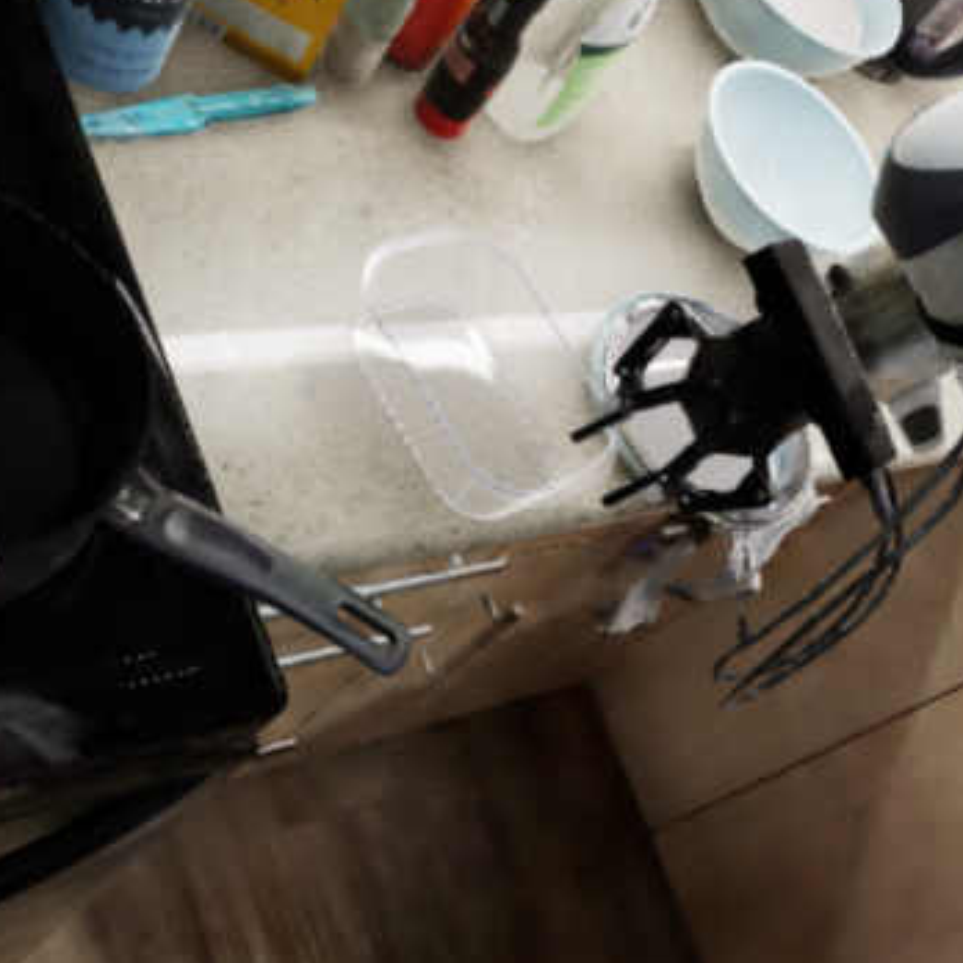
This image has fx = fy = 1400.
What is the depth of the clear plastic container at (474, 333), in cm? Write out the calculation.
Actual size ~ 20.0 cm
Edges: (392, 238), (554, 503)
Apparent size = sqrt((554 - 392)**2 + (503 - 238)**2) = 311 px
Depth = focal length * actual size / apparent size = 1400 * 20.0 / 311 = 90.0 cm
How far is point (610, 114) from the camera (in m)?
1.163
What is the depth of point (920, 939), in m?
1.524
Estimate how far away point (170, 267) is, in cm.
86.2
